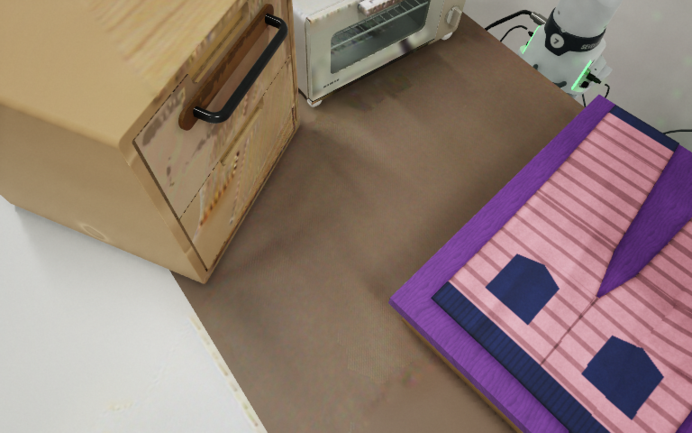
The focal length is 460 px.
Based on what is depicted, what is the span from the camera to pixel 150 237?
57.1cm

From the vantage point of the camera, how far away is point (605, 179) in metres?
0.67

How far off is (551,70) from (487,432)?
2.618 ft

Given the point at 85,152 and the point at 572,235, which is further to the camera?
the point at 572,235

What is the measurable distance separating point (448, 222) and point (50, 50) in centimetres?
56.6

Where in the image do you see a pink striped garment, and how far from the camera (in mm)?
(638,339), 550 mm

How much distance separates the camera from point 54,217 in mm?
678

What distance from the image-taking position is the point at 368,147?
2.644 ft

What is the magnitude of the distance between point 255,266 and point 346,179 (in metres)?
0.21

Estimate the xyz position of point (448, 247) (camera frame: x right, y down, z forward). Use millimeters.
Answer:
(136, 41, 608)

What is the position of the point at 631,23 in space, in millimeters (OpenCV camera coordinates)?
(827, -558, 1323)

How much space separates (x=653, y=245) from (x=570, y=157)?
16.5 centimetres

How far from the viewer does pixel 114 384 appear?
59.8 centimetres

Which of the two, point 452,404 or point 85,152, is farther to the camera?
point 452,404

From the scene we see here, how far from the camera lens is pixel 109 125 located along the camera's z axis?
0.39 meters

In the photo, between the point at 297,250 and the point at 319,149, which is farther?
the point at 319,149

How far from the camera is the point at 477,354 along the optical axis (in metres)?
0.54

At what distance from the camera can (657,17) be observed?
126.0 centimetres

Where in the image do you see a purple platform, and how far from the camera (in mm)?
(405, 301), 568 mm
